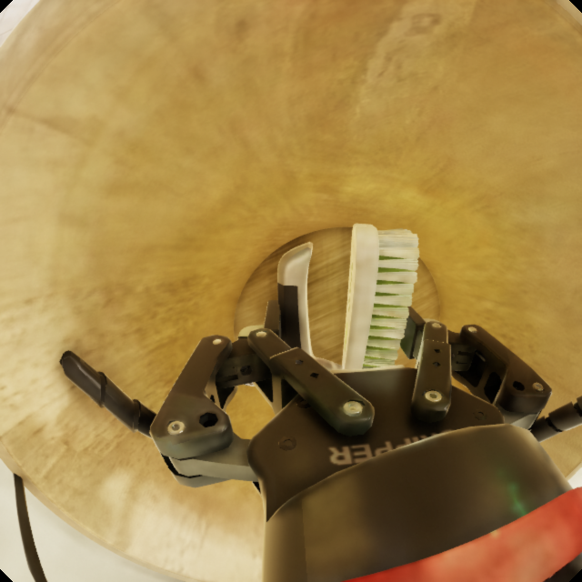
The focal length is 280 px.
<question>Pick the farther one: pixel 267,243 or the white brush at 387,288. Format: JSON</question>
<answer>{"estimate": "pixel 267,243"}</answer>
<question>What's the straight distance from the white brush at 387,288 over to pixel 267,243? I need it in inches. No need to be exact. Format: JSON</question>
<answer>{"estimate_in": 3}</answer>
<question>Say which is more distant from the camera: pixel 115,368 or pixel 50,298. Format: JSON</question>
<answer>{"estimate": "pixel 115,368"}</answer>
